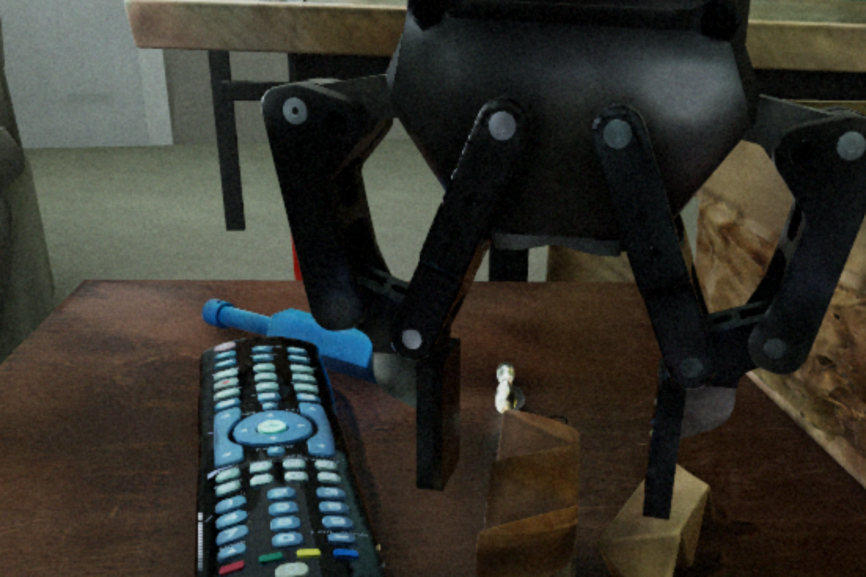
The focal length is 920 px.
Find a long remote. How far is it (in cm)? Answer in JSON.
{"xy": [285, 434], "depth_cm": 29.9}
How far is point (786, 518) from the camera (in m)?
0.323
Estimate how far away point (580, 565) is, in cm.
29.0
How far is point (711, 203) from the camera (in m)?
0.458
